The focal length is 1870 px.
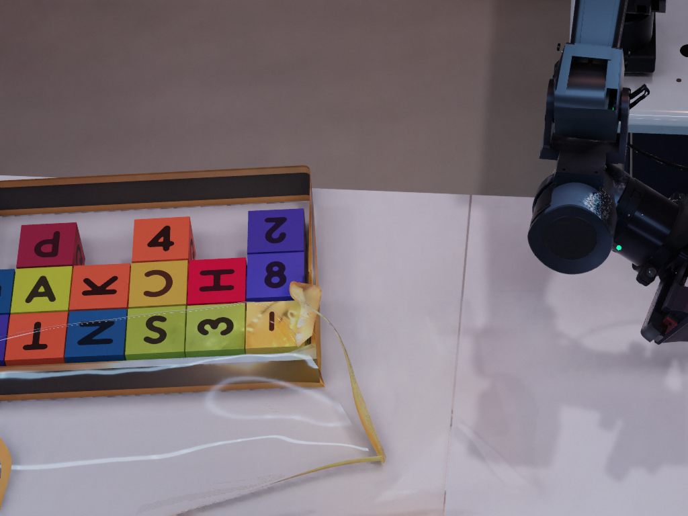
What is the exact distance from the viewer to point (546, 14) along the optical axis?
2.973 metres

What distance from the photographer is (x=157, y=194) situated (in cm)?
170.7

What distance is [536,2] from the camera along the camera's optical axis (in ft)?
9.820

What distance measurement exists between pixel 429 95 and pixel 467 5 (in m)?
0.212

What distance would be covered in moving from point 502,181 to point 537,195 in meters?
1.330

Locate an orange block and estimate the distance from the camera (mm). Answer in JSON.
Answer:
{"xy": [154, 241], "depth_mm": 1629}

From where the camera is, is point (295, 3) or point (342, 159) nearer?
point (342, 159)

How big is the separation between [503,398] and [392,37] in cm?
147.1

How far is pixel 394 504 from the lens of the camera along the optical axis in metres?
1.499

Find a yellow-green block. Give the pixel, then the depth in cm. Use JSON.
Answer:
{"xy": [34, 288], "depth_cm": 160.1}

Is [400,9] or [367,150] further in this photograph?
[400,9]

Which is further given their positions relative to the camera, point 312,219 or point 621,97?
point 312,219

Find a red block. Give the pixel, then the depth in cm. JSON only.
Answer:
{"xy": [68, 250], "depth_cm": 162.7}

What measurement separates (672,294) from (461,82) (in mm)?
1491

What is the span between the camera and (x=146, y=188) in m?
1.701

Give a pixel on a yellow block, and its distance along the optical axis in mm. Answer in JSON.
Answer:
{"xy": [155, 277], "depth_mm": 1602}

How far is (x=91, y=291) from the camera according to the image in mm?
1595

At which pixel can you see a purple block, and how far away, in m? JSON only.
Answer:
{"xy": [262, 233], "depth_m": 1.628}

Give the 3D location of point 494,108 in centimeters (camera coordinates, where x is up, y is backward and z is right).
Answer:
(22.7, -284.1, 22.8)

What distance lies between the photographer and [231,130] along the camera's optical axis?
9.315 feet

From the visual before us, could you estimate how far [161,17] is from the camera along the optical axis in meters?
3.016

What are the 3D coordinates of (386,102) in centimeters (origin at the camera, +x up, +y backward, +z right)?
(23.8, -286.2, 6.5)
